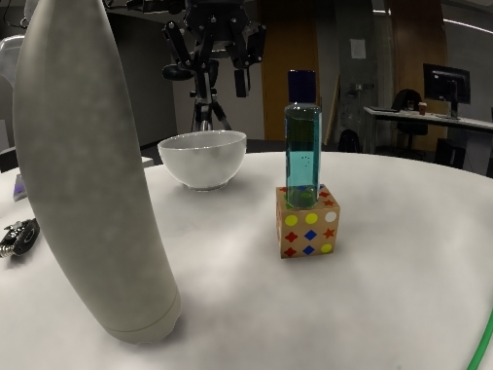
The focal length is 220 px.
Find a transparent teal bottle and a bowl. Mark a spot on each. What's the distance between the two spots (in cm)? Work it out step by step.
Transparent teal bottle: at (306, 143), depth ≈ 16.5 cm
Bowl: at (209, 170), depth ≈ 32.0 cm
Difference in the image plane ≈ 10.3 cm
Depth difference = 32.0 - 16.5 = 15.5 cm
Total distance = √(difference in the image plane² + depth difference²) = √(10.3² + 15.5²) = 18.6 cm
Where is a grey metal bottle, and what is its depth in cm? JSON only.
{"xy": [76, 44], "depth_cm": 6.1}
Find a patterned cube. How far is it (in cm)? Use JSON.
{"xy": [305, 223], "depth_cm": 18.6}
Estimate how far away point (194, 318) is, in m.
0.136
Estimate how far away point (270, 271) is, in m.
0.185
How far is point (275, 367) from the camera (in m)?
0.096
